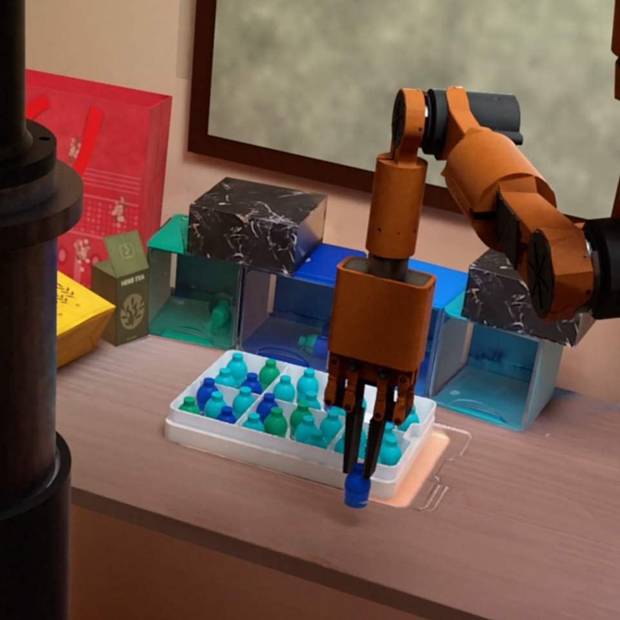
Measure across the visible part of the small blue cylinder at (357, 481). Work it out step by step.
Real size ≈ 4.4 cm
Opposite edges: (356, 508), (358, 462)
Size in the image = √((358 − 356)² + (508 − 462)²) = 46 px
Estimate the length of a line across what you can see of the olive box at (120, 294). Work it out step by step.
Real size ≈ 13.4 cm
Opposite edges: (120, 233), (120, 345)
Size in the image = 345 − 233 = 112 px
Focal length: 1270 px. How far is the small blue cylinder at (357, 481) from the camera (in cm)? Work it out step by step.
Depth = focal length × real size / size in the image = 1270 × 4.4 / 46 = 121.5 cm
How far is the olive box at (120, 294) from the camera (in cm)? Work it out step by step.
Depth = focal length × real size / size in the image = 1270 × 13.4 / 112 = 151.9 cm
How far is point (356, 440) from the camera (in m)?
1.191
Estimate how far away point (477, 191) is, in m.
0.879
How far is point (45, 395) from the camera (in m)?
0.746
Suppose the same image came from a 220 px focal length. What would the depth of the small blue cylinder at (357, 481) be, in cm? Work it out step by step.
Depth = focal length × real size / size in the image = 220 × 4.4 / 46 = 21.0 cm
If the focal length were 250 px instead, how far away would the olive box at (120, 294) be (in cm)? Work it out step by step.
Depth = focal length × real size / size in the image = 250 × 13.4 / 112 = 29.9 cm
